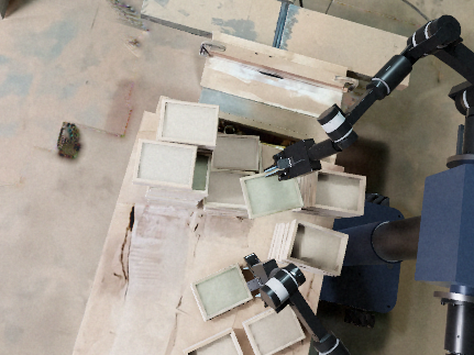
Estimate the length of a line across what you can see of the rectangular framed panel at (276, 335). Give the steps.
True span ≈ 13.2 cm
Opposite edges: (265, 312), (283, 349)
Apparent span = sqrt((283 - 265)^2 + (349 - 312)^2) = 41 px
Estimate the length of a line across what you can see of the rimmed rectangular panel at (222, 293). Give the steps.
True span ≈ 13.4 cm
Opposite edges: (213, 272), (229, 309)
Apparent span = sqrt((229 - 213)^2 + (309 - 272)^2) = 40 px
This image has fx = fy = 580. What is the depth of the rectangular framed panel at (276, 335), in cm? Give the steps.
Depth = focal length * true span / apparent span = 580 * 13.2 / 41 = 186.7 cm
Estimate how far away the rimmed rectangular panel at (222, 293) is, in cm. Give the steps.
Depth = focal length * true span / apparent span = 580 * 13.4 / 40 = 194.3 cm
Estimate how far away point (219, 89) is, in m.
2.22
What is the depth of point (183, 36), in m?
3.09
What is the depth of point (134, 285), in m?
1.99
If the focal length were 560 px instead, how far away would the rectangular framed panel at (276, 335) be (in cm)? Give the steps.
Depth = focal length * true span / apparent span = 560 * 13.2 / 41 = 180.3 cm
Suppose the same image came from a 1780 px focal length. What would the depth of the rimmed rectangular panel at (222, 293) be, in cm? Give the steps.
Depth = focal length * true span / apparent span = 1780 * 13.4 / 40 = 596.3 cm
